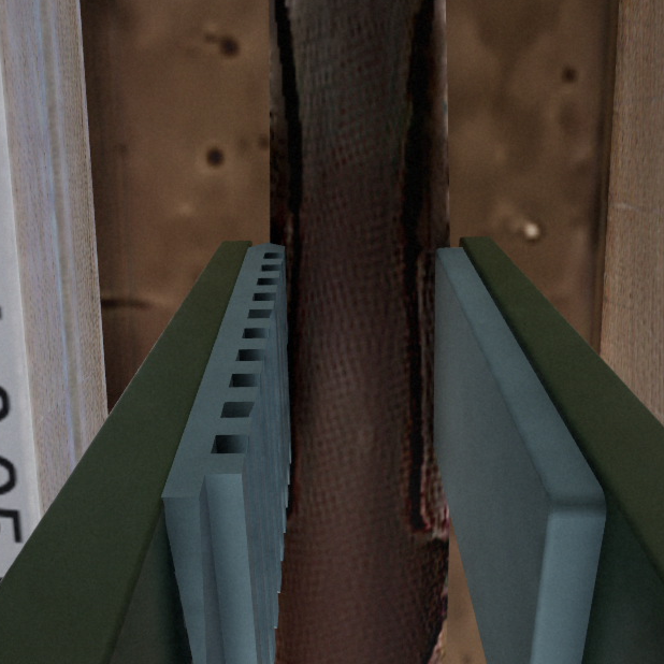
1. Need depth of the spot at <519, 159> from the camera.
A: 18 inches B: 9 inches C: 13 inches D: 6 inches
D
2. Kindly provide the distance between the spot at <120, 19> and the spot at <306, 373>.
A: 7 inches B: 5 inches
B
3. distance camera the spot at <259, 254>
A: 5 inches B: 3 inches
B
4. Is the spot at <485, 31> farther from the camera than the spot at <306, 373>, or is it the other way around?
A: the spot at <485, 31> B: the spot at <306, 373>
A
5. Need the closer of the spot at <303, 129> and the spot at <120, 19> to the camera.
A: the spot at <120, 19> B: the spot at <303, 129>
B
